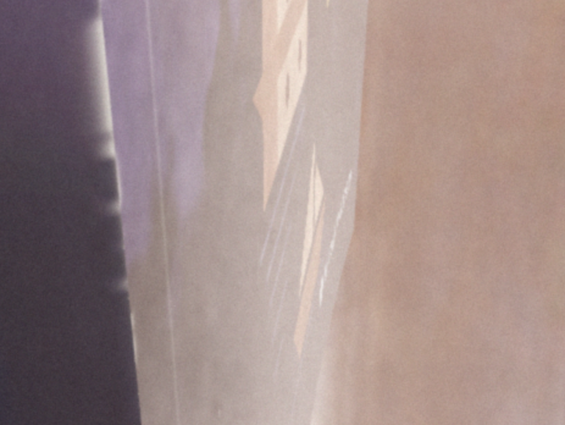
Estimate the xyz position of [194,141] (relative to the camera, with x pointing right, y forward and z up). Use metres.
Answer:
(-0.005, 0.068, 0.004)

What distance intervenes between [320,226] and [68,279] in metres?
0.105

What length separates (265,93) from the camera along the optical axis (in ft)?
0.315

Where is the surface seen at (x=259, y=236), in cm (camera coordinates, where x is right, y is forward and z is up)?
(-0.2, 9.7, -0.2)

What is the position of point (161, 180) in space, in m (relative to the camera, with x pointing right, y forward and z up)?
(-0.006, 0.061, 0.002)

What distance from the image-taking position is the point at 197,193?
0.229ft

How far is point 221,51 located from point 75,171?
0.082ft

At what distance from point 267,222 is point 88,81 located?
53 mm

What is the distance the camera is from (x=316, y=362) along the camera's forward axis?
170 mm

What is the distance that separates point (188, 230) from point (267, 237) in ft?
0.116

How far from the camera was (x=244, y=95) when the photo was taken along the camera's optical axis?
0.085 metres

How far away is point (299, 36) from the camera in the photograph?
0.118 m

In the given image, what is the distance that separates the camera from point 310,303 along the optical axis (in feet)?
0.500

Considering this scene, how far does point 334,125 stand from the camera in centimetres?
16.8

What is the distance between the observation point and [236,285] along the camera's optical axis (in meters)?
0.086

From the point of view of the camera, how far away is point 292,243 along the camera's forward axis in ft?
0.407
